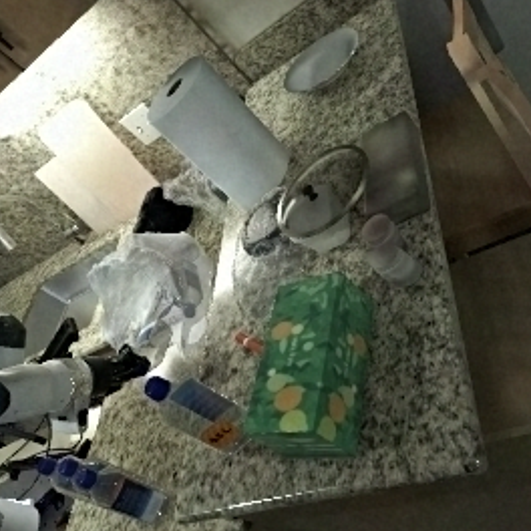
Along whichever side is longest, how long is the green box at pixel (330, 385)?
It comes to about 25 cm.
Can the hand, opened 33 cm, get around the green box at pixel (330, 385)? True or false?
True.
